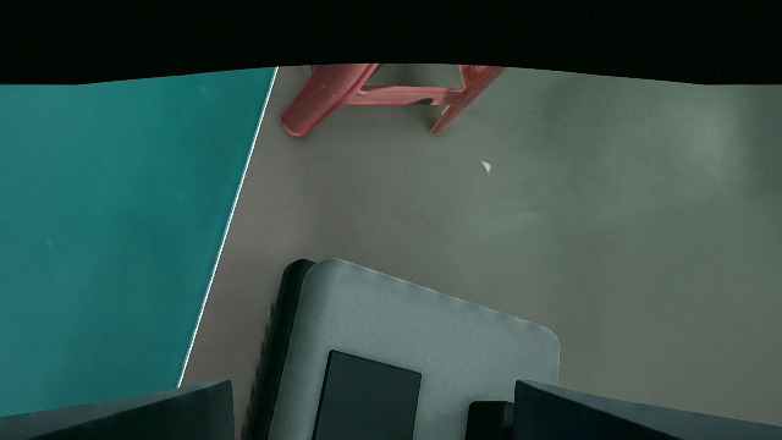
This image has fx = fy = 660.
Forward gap along the gripper's pointing direction between gripper tips and the spot at pixel (163, 138)? Use cm. Answer: 19
Tell the distance of the fingers tips to the spot at pixel (128, 344). Use cm. Answer: 19
Compute the x-y correction (tool frame, no approach) needed to point the gripper at the spot at pixel (163, 138). Use cm. Answer: 10 left; 4 up
how much left or right till im lined up with the spot at pixel (81, 254)
Use cm. Answer: 13 left
How far does the TCP still need to travel forward to reach the level of the spot at pixel (81, 254)? Use cm. Answer: 15
